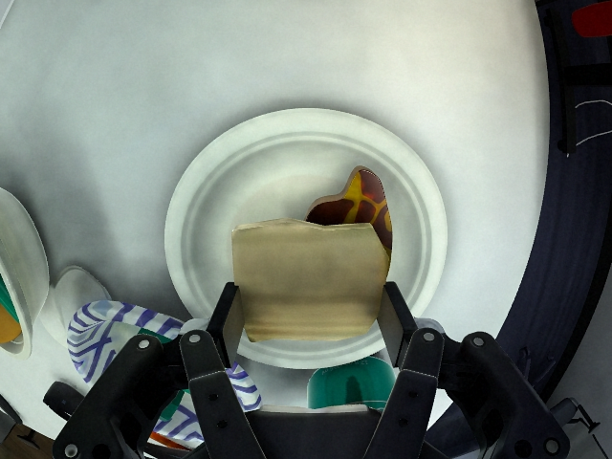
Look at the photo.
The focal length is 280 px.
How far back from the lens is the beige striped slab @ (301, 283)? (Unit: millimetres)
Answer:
The beige striped slab @ (301, 283) lies at roughly 124 mm from the camera.
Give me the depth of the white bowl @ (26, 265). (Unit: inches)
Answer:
From the lens, the white bowl @ (26, 265) is about 4.7 in away.
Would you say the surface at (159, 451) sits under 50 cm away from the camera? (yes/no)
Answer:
Yes.
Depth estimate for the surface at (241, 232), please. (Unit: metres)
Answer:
Along the camera's viewing axis, the surface at (241, 232) is 0.114 m out.
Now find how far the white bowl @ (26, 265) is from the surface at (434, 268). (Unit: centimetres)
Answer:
The actual distance between the surface at (434, 268) and the white bowl @ (26, 265) is close to 25.6 cm.
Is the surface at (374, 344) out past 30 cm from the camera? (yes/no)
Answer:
No.
